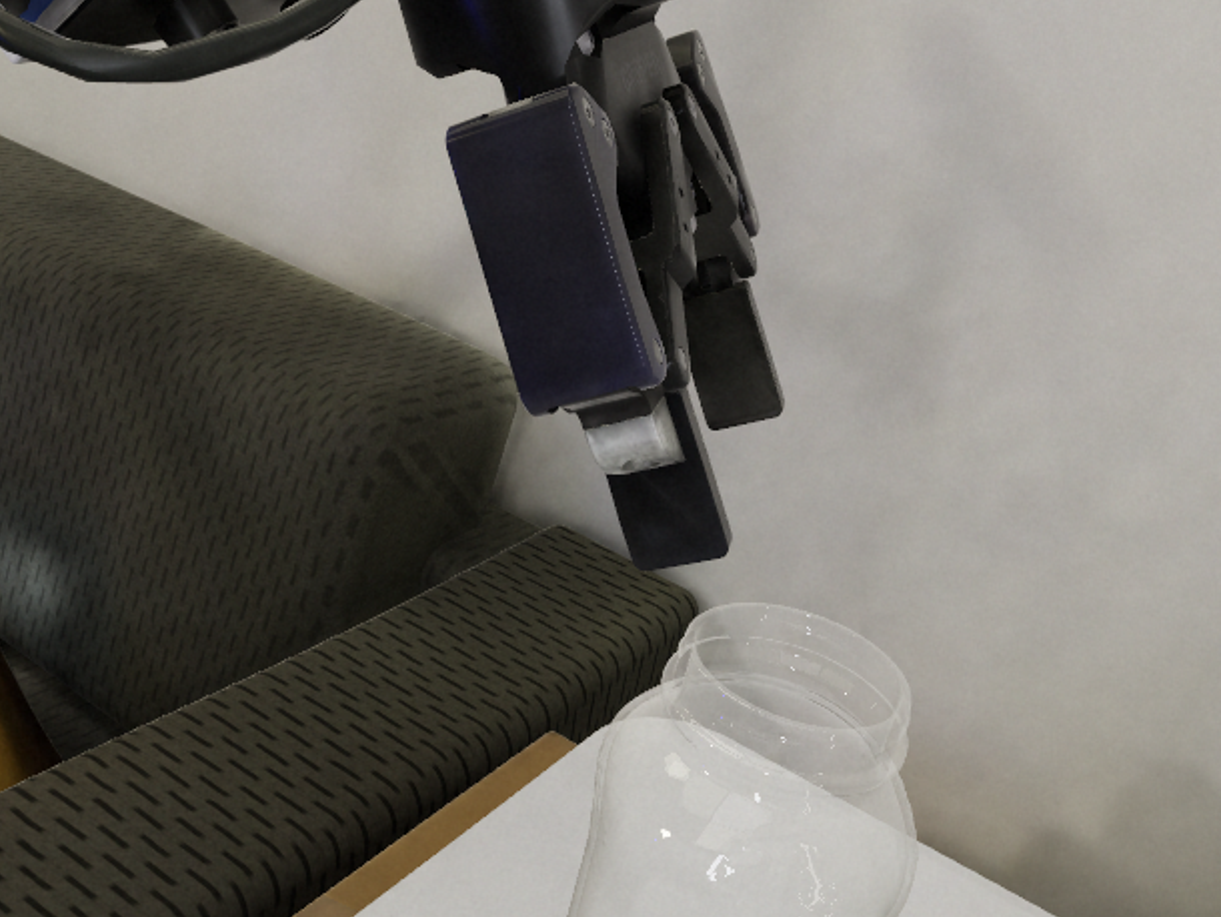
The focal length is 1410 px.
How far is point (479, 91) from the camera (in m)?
0.876
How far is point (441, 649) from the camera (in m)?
0.746
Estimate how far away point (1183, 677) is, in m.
0.705
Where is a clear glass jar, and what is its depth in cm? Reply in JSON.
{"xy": [775, 727], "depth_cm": 33.6}
